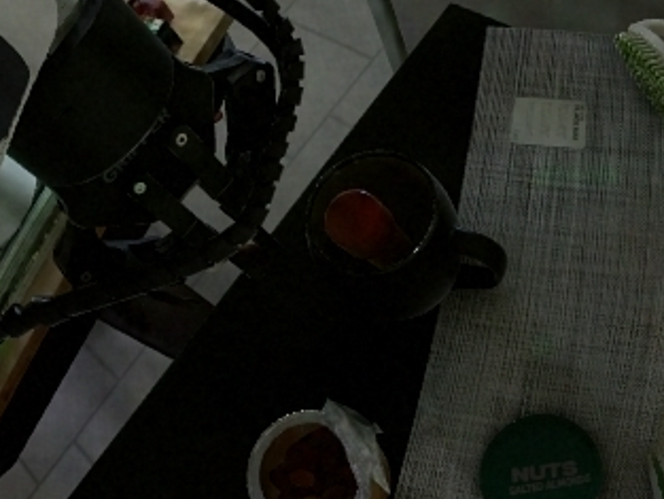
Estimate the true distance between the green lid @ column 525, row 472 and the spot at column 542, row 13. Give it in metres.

0.53 meters

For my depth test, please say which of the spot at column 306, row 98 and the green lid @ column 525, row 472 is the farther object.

The spot at column 306, row 98

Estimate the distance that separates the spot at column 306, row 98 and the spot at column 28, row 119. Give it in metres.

1.39 meters

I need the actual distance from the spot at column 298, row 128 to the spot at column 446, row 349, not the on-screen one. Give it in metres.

1.11 meters

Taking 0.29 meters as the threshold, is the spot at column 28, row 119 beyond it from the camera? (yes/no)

No

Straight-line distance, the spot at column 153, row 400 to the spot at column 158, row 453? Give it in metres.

0.05 meters

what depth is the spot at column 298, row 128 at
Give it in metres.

1.55 meters

